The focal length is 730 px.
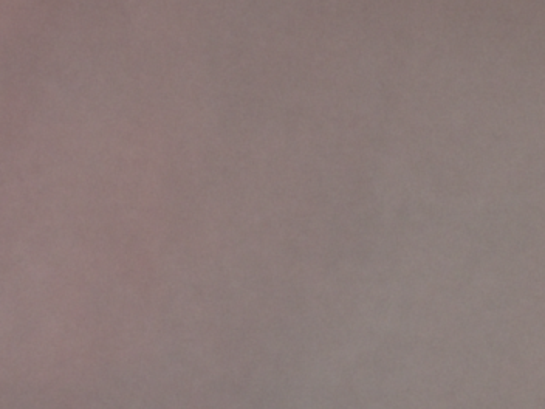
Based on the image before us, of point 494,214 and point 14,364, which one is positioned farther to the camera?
point 14,364

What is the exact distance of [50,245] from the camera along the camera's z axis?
9.9cm

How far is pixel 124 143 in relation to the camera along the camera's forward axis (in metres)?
0.09

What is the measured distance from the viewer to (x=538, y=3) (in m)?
0.08

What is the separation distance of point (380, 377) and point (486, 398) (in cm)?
1.4

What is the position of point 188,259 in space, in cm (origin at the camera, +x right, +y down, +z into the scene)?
(-1.1, 0.7, 9.4)

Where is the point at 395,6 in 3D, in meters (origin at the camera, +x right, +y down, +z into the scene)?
(0.013, -0.021, 0.079)

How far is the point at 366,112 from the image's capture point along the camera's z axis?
0.08m

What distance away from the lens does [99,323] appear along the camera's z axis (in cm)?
10.1

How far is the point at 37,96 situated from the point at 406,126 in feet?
0.15

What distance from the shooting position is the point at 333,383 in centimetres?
9.5

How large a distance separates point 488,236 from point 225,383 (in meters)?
0.04

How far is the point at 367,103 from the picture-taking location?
0.272 ft

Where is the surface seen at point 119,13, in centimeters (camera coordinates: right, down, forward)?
(-1.8, -2.2, 8.7)

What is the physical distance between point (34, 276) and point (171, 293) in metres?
0.02

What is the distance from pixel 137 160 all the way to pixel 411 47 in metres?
0.04

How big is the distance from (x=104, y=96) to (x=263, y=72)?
0.066ft

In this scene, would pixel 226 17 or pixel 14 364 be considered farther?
pixel 14 364

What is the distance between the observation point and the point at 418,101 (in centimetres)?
8.1

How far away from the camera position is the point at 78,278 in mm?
99
